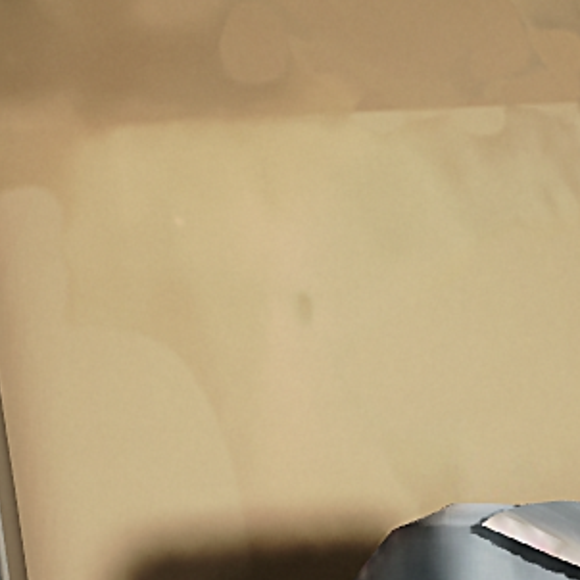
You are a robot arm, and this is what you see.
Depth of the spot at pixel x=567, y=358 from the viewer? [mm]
260 millimeters.

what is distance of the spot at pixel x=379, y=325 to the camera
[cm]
26.6 centimeters.

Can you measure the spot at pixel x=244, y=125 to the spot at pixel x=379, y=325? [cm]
6.1 centimeters.

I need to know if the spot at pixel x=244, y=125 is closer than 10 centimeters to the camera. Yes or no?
No.

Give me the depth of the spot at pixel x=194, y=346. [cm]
26.4 centimeters.

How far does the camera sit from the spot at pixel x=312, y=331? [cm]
26.6 centimeters.

